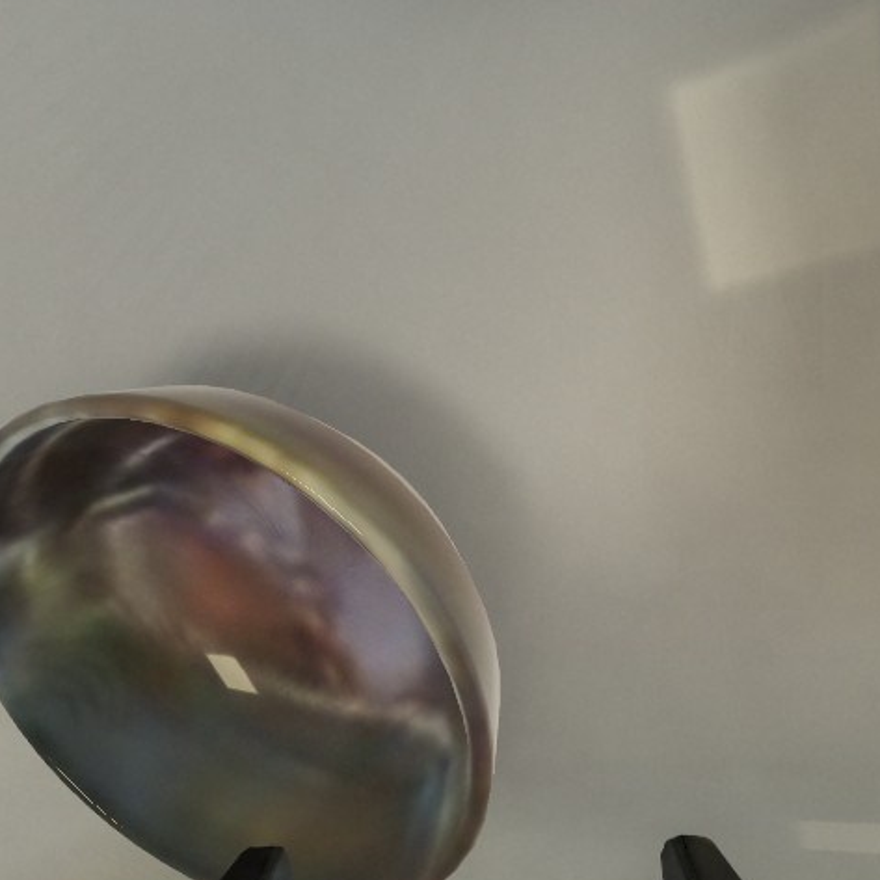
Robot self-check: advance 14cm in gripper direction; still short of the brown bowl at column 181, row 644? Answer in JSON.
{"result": false}
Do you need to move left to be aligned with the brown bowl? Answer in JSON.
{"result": true}
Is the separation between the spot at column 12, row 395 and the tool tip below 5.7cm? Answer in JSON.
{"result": false}
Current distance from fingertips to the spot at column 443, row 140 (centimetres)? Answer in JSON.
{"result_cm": 9.8}
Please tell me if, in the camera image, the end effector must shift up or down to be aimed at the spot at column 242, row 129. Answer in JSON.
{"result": "up"}
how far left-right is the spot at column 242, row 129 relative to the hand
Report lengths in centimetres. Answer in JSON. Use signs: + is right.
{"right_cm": -3.7}
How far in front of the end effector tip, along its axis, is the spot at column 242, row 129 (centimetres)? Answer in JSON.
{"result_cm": 7.1}
